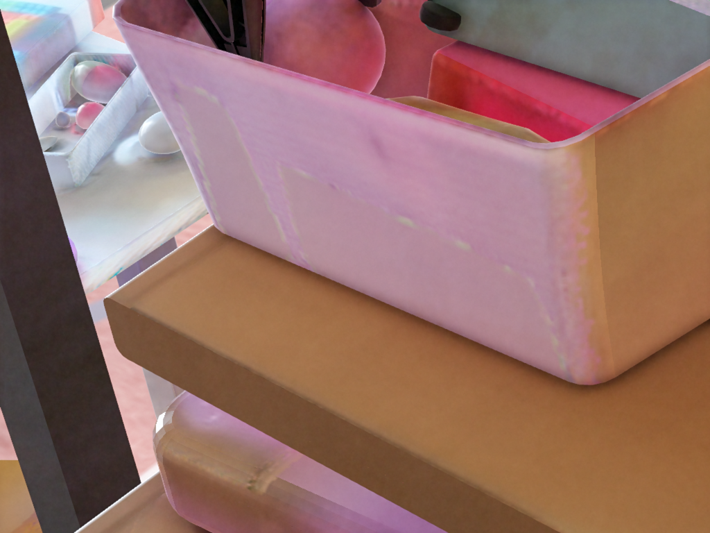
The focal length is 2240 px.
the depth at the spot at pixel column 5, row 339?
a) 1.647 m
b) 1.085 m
b
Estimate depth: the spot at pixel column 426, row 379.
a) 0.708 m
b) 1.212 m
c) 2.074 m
a
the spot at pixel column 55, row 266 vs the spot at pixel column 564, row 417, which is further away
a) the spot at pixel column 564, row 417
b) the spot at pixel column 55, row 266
b
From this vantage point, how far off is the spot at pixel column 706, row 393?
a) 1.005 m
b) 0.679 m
b
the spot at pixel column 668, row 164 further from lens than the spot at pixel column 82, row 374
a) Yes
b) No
b
